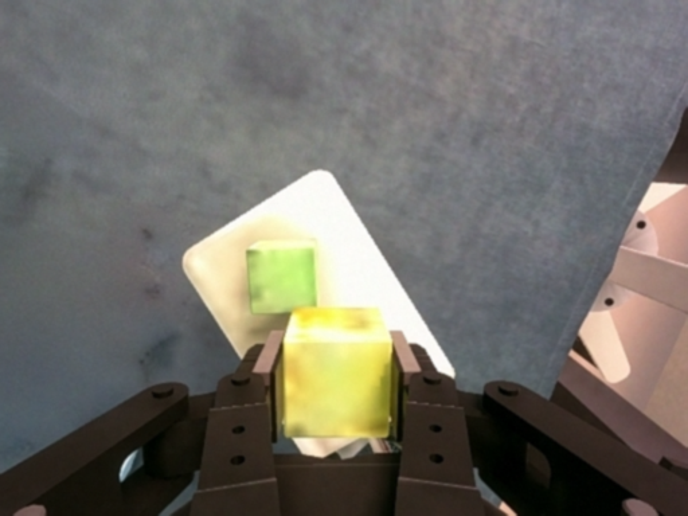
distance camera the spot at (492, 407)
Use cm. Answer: around 10.1 cm
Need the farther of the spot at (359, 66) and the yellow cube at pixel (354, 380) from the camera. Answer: the spot at (359, 66)
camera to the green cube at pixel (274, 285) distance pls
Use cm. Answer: around 21.3 cm
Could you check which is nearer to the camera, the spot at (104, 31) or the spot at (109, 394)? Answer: the spot at (104, 31)
